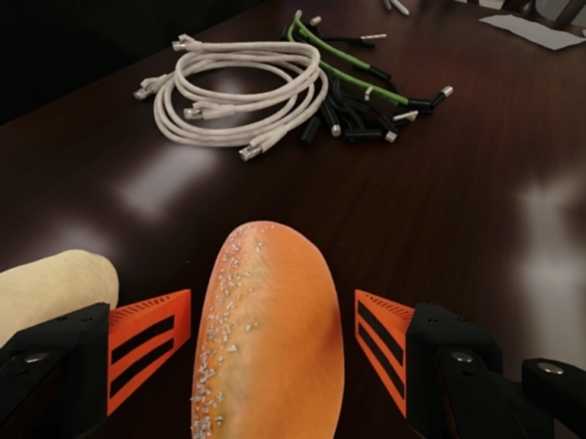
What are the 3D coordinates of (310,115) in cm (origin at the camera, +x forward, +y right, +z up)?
(30.2, 1.9, 11.7)

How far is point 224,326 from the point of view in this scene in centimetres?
11.0

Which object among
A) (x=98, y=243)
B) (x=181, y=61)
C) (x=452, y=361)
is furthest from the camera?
(x=181, y=61)

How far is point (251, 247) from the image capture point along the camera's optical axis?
0.141 metres

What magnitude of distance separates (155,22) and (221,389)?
0.546 m

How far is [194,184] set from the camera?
24.4cm

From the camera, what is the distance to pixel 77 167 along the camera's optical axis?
250mm

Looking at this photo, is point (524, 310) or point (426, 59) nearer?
point (524, 310)

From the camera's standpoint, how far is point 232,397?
0.094m

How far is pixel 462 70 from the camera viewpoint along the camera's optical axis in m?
0.398

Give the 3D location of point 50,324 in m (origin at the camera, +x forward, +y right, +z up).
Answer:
(0.087, -0.079, -0.034)

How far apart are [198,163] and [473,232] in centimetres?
25.3

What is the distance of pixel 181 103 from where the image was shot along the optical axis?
0.319 m

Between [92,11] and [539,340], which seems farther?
[92,11]

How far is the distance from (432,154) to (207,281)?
253 mm

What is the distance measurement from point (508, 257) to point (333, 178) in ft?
0.508

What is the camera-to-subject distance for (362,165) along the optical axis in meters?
0.267

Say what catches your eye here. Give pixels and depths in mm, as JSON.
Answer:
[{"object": "coiled white cable", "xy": [215, 108], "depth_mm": 261}, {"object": "orange bread roll", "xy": [292, 379], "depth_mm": 103}]
